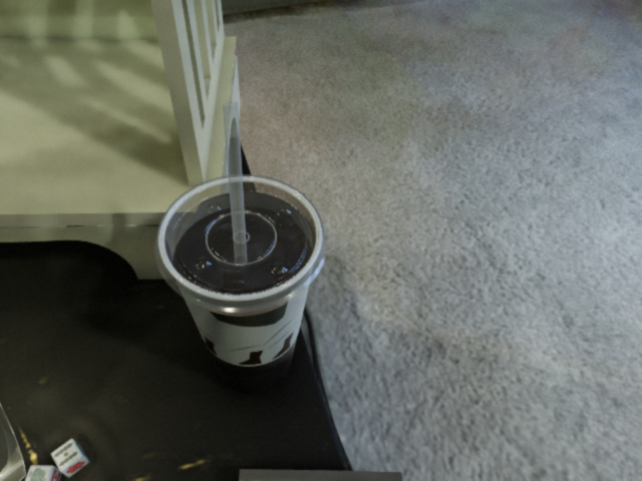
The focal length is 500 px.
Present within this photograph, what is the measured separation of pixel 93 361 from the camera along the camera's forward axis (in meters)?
0.380

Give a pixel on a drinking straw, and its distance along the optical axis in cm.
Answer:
[233, 175], 24.8 cm

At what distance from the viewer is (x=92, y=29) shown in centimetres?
51.1

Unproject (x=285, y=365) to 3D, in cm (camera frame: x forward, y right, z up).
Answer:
(35.2, -2.6, -8.9)

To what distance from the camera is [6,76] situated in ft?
1.536

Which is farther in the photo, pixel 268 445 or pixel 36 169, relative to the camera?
pixel 36 169

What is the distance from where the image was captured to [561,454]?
0.744 m

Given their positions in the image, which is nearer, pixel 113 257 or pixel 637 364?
pixel 113 257

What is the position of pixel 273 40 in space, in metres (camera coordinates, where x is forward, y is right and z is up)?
(1.471, -0.143, 0.596)

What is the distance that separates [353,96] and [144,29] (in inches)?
33.34

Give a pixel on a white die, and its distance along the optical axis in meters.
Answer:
(72, 452), 0.321 meters

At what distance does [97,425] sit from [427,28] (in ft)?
4.996

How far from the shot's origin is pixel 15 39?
1.675 feet

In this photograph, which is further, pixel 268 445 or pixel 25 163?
pixel 25 163

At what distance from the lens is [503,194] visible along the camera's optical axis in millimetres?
1090

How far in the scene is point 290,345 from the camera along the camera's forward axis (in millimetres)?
327

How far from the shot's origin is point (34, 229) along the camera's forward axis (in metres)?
0.372

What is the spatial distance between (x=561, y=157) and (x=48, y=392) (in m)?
1.158

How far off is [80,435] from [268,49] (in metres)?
1.295
